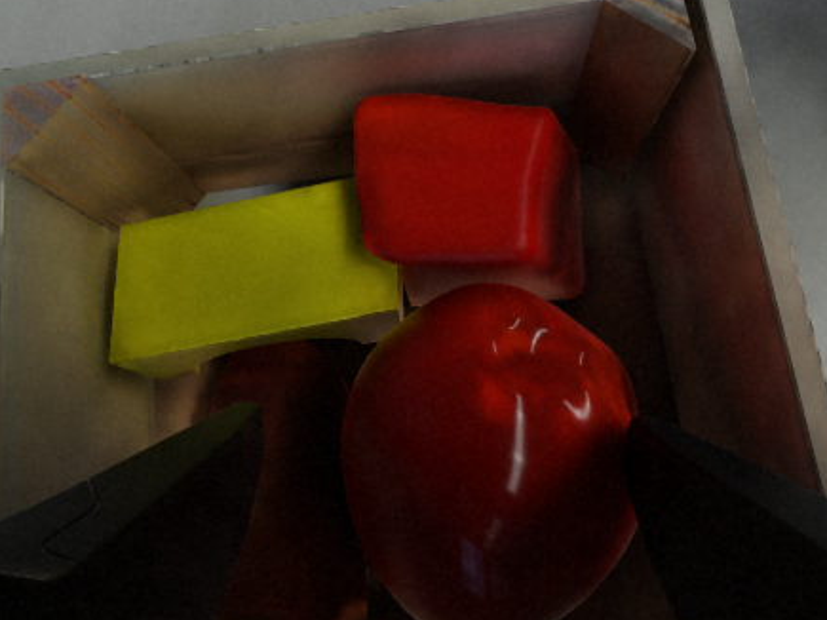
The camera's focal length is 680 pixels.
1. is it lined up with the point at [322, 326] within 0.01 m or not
No.
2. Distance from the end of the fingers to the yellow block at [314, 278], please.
0.046 m.
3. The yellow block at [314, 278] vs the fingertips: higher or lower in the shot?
Higher.
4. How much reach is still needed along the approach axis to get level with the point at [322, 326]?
0.031 m.
